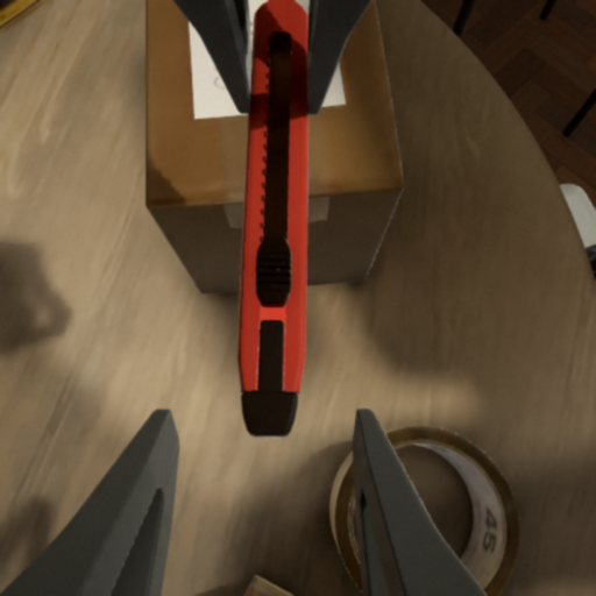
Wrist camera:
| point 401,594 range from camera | 0.07 metres |
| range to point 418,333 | 0.33 metres |
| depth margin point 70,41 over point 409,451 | 0.09 metres |
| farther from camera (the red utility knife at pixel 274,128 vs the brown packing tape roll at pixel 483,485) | the brown packing tape roll |
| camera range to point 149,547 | 0.10 metres |
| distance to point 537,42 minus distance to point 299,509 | 1.03 metres |
